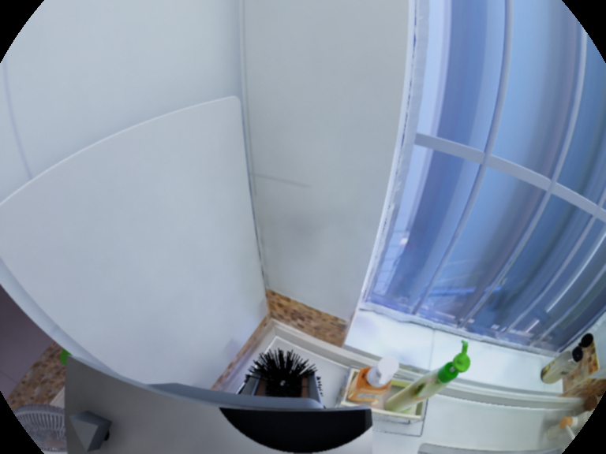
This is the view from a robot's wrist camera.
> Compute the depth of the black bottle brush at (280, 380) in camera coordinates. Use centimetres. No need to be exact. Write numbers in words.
Nine centimetres
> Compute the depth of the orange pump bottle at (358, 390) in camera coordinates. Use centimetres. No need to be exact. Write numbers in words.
Thirty-eight centimetres
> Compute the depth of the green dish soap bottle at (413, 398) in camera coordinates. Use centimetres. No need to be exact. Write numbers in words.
Thirty-two centimetres
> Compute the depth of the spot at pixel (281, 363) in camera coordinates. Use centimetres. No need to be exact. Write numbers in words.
Nine centimetres
